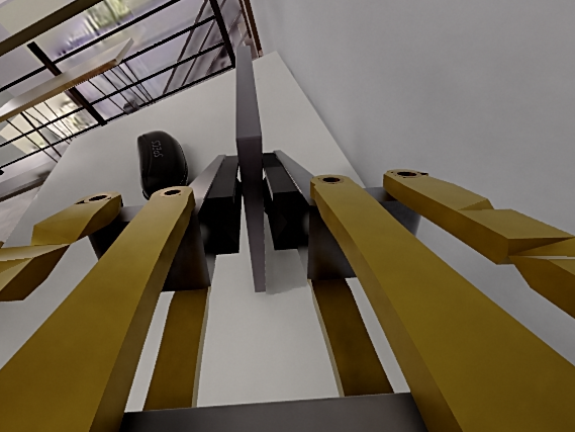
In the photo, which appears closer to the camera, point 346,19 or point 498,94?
point 498,94

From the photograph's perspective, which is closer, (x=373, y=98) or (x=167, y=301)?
(x=373, y=98)

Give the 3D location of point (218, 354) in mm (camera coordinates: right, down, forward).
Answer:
(-65, 120, 190)

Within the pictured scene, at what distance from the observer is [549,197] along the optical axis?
9.5 centimetres

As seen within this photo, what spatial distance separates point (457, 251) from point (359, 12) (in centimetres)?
16.9

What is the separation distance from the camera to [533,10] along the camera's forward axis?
0.079 meters

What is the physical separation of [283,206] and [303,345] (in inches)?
6.26

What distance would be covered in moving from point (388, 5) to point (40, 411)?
0.626ft

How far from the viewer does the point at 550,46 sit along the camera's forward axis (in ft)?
0.258

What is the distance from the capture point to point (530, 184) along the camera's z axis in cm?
9.9

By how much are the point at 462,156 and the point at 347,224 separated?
117 millimetres

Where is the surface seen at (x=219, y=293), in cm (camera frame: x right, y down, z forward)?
(-7.5, 7.8, 22.0)

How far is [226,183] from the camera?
75 millimetres

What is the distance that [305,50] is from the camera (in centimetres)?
31.0

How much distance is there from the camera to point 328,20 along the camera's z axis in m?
0.211

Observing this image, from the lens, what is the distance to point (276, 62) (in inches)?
19.79

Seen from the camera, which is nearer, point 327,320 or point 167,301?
point 327,320
